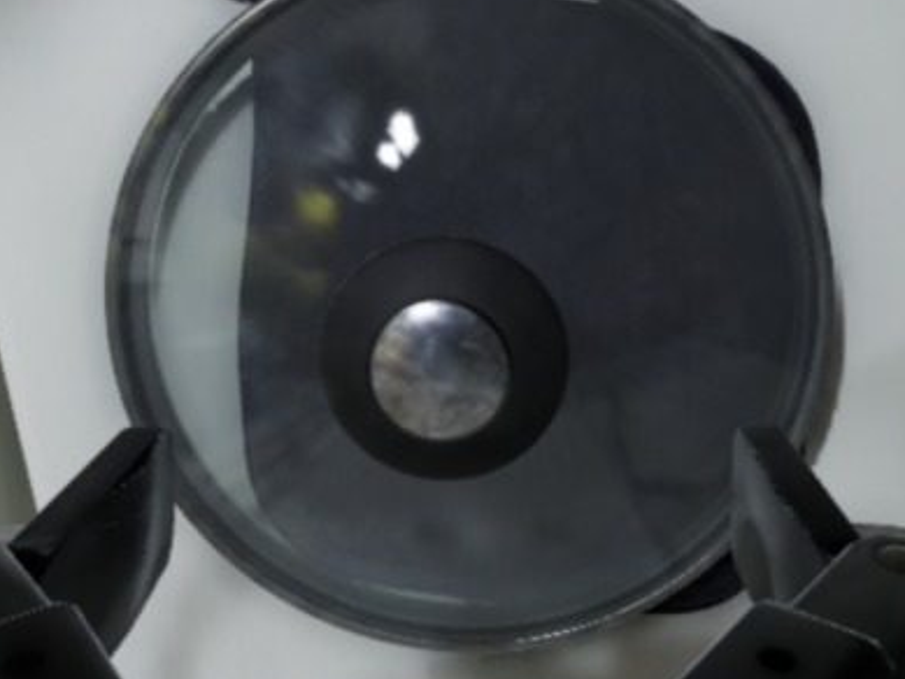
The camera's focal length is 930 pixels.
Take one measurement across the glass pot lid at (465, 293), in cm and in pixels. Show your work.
True size ≈ 18.8 cm
Opposite edges: (258, 584), (676, 0)
Apparent size = √((676 - 258)² + (584 - 0)²) = 718 px
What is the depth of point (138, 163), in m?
0.24
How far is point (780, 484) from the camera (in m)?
0.12
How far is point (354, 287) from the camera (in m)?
0.20
